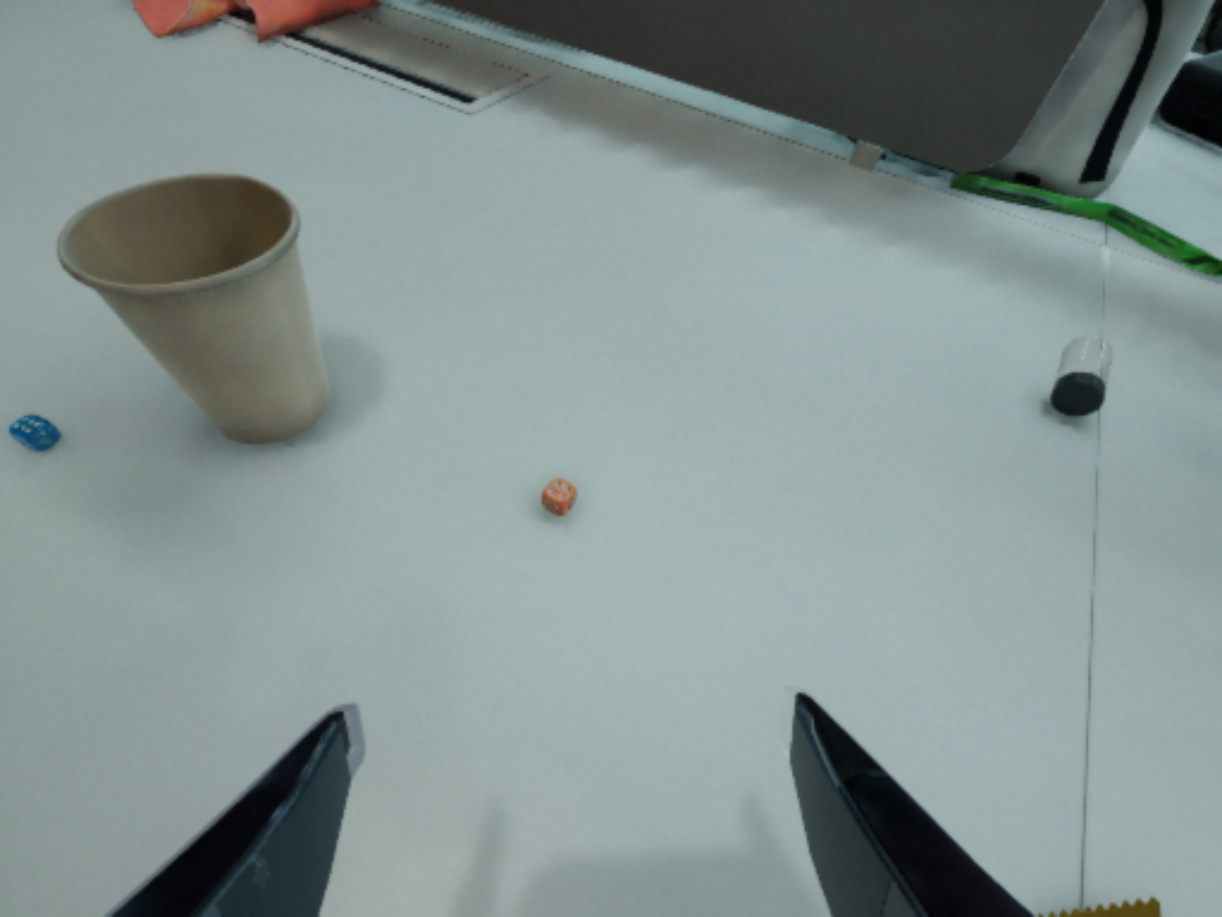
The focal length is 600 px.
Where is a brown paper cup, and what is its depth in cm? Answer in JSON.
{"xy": [268, 376], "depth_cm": 24.5}
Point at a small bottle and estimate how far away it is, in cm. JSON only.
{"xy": [1091, 359], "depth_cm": 33.7}
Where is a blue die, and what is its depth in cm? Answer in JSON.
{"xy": [39, 435], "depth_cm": 25.6}
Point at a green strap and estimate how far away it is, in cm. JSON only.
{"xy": [1187, 254], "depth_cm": 46.3}
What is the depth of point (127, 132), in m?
0.44
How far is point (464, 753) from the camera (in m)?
0.20
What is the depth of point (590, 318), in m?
0.35
